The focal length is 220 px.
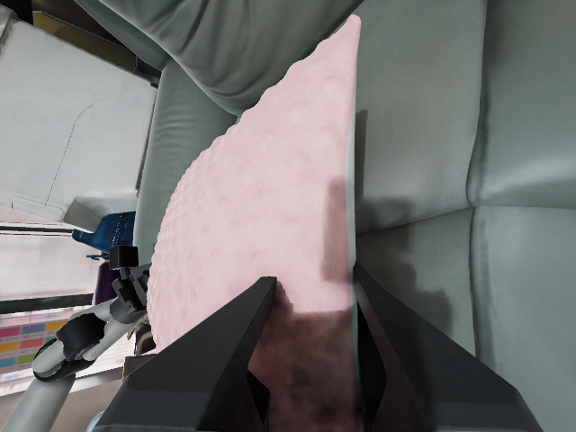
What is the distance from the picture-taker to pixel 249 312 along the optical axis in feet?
0.21

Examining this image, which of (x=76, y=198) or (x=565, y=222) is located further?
(x=76, y=198)

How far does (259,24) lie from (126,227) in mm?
872

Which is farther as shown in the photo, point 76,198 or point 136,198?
point 136,198

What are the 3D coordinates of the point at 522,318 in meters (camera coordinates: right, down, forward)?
(0.119, 0.052, 0.099)

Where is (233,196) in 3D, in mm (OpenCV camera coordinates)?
(-25, -9, 108)

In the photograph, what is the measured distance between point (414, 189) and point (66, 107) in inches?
30.11

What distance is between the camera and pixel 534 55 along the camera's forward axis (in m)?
0.12

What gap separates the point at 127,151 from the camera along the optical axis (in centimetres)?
61.9

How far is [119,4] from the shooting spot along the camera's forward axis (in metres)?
0.41

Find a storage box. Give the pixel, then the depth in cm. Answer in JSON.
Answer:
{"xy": [57, 133], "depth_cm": 55.5}

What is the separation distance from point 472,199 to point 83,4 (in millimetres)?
854

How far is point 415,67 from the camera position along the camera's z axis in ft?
0.59

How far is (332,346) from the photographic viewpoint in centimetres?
7.9

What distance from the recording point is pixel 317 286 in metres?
0.08

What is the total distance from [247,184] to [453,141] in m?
0.15

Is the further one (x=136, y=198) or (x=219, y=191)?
(x=136, y=198)

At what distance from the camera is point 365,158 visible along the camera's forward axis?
20.4cm
